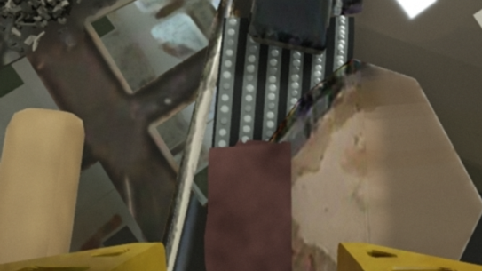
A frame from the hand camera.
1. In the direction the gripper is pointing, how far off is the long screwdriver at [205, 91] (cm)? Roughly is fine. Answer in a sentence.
In the pointing direction, the distance still to close between the jaws and the long screwdriver at [205, 91] is 6 cm.
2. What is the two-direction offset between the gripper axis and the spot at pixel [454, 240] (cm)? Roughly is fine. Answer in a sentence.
In the gripper's own frame, pointing the fingers straight at the spot at pixel [454, 240] calls for a shift of 7 cm right and 3 cm down.
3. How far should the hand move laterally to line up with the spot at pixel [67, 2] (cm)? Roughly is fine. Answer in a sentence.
I need to move sideways to line up with the spot at pixel [67, 2], and the move is 8 cm left.
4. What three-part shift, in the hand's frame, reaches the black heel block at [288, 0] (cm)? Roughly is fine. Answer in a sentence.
The gripper-frame move from the fingertips to the black heel block at [288, 0] is 1 cm right, 6 cm up and 6 cm forward.
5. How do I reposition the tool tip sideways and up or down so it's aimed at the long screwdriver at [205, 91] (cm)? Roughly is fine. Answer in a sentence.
Aiming the tool tip at the long screwdriver at [205, 91] without moving forward requires 2 cm left and 3 cm up.
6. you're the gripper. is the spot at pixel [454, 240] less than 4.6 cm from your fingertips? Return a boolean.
False
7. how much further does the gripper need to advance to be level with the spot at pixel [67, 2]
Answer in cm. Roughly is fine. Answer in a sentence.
Depth-wise, along the approach, the spot at pixel [67, 2] lies in front of the fingers by 7 cm.
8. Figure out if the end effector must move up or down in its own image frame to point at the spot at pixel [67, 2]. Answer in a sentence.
Going by the hand-eye camera, the hand must shift toward the spot at pixel [67, 2] up.
